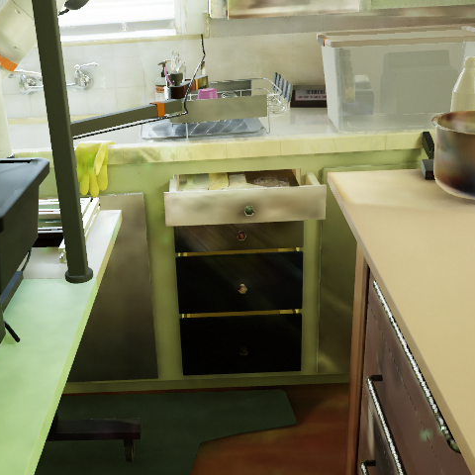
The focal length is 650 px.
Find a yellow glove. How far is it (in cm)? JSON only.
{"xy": [88, 163], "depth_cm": 194.2}
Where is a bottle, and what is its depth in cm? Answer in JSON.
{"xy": [472, 96], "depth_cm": 144.2}
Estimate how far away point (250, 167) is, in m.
1.974
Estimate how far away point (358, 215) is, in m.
1.308
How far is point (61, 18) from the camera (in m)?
2.352
